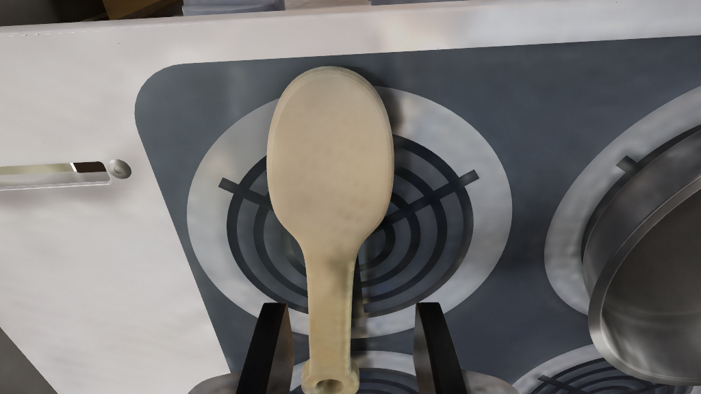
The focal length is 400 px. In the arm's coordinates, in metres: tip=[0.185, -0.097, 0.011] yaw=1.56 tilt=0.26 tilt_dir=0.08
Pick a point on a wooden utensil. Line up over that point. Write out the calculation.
Wooden utensil: pixel (326, 107)
Where the gripper would land: (349, 271)
Gap right in the picture ≈ -0.007 m
Gap up in the picture ≈ 0.060 m
Picture right, in the arm's axes = (cos(yaw), sin(yaw)) = (cos(1.56), sin(1.56)) = (0.011, 1.000)
Picture up, in the arm's axes = (-sin(yaw), cos(yaw)) = (-1.000, 0.011)
Move = gap right * picture right + gap up * picture up = -0.007 * (0.011, 1.000) + 0.060 * (-1.000, 0.011) = (-0.060, -0.006) m
Target = tip + move = (0.185, -0.097) + (-0.060, -0.006) = (0.125, -0.103) m
Length of the move = sqrt((-0.060)^2 + (-0.006)^2) = 0.060 m
Lined up before the move (within 0.02 m)? 0.060 >= 0.02, so no
